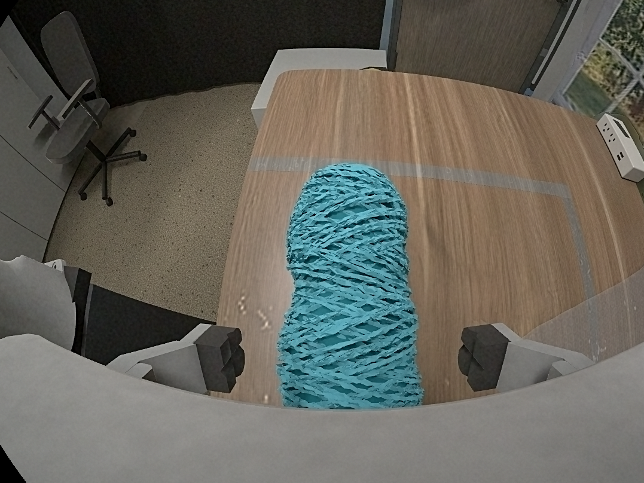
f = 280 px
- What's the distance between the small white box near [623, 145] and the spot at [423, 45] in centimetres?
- 143.4 centimeters
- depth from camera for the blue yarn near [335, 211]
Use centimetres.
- 20.4 centimeters
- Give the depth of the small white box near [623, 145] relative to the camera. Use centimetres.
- 27.3 centimeters
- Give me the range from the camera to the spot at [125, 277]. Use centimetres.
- 123.6 centimeters
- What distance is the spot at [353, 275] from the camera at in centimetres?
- 18.5 centimeters
